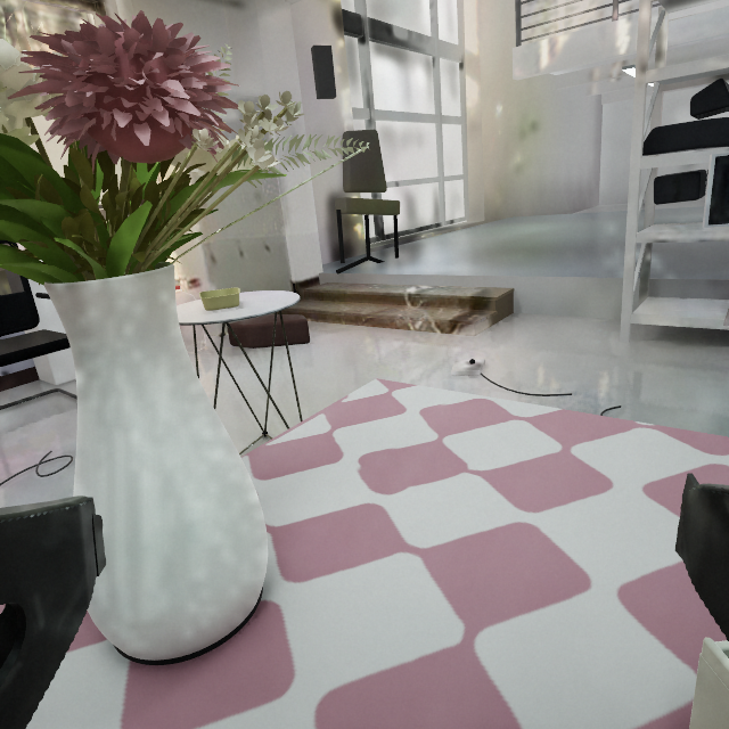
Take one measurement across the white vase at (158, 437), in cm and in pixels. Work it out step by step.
Actual size ≈ 20.2 cm
Opposite edges: (137, 273), (188, 660)
Size in pixels = √((188 − 137)² + (660 − 273)²) = 390 px
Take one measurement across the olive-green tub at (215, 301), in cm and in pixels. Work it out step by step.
Actual size ≈ 12.9 cm
Opposite edges: (201, 301), (238, 297)
Size in pixels = √((238 − 201)² + (301 − 297)²) = 37 px
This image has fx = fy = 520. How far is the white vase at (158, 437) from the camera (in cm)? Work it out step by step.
Distance = focal length × actual size / size in pixels = 520 × 20.2 / 390 = 26.9 cm
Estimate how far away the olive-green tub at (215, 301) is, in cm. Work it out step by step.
Distance = focal length × actual size / size in pixels = 520 × 12.9 / 37 = 181.3 cm
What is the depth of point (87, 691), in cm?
26.7
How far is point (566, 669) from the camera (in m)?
0.253
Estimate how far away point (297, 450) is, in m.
0.500
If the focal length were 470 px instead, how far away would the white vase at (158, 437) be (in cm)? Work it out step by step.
Distance = focal length × actual size / size in pixels = 470 × 20.2 / 390 = 24.3 cm
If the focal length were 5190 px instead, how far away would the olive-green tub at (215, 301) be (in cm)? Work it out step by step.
Distance = focal length × actual size / size in pixels = 5190 × 12.9 / 37 = 1809.5 cm
